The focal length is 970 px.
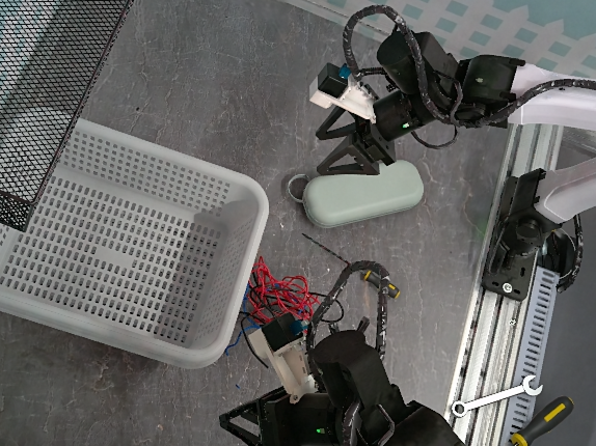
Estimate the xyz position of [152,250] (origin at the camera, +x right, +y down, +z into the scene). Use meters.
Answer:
(-0.201, 0.038, 1.345)

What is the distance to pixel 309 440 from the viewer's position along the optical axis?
1.026m

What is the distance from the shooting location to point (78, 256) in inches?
51.97

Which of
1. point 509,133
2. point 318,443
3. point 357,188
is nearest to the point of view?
point 318,443

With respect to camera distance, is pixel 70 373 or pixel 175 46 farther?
pixel 175 46

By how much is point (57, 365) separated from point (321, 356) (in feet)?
1.555

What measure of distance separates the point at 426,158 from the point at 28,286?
0.638m

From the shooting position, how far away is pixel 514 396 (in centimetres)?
141.4

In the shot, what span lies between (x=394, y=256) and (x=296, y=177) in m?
0.189

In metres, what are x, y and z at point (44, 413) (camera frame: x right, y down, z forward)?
(-0.328, 0.246, 1.266)

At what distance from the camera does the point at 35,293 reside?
51.33 inches

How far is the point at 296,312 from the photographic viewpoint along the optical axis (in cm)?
139.3

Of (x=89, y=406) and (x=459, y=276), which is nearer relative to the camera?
(x=89, y=406)

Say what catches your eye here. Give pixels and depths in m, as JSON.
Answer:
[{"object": "pale green case", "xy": [356, 205], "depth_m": 1.430}, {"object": "white plastic basket", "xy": [234, 211], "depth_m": 1.351}, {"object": "silver wrench", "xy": [516, 389], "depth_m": 1.411}]

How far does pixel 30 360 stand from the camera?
4.227ft

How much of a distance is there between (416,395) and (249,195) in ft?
1.230

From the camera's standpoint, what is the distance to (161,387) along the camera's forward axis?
1.311 meters

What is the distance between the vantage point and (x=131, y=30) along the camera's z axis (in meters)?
1.512
